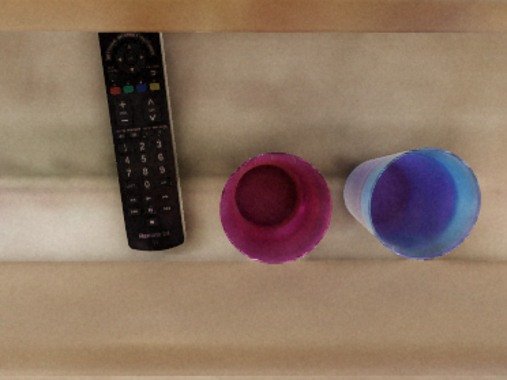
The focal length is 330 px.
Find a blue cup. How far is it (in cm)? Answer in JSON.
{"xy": [401, 191], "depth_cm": 30.0}
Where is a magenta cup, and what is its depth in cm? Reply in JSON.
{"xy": [256, 196], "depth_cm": 30.1}
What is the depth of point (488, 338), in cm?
17.8
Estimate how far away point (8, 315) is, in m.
0.205
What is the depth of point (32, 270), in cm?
28.6
